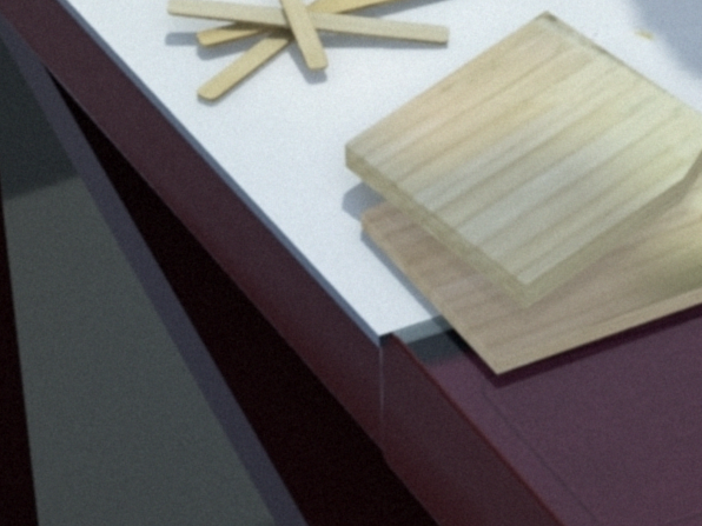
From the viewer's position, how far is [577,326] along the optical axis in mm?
1191

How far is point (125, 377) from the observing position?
2.25m

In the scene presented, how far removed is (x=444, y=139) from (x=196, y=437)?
0.97 meters

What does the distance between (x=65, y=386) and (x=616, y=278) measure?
107.4cm

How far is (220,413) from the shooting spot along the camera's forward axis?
4.297 ft

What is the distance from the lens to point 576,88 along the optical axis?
1282 mm

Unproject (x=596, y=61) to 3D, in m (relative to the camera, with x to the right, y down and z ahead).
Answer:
(0.095, -0.078, 1.295)

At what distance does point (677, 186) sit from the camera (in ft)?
4.06

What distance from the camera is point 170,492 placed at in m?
2.16

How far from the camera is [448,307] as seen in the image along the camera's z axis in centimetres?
120.1

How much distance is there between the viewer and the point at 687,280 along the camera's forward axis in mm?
1209

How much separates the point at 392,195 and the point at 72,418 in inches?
39.48

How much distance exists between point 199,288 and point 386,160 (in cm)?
12.1

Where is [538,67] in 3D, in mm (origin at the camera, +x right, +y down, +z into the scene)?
(72, -75, 1293)

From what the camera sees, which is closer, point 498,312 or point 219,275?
point 498,312
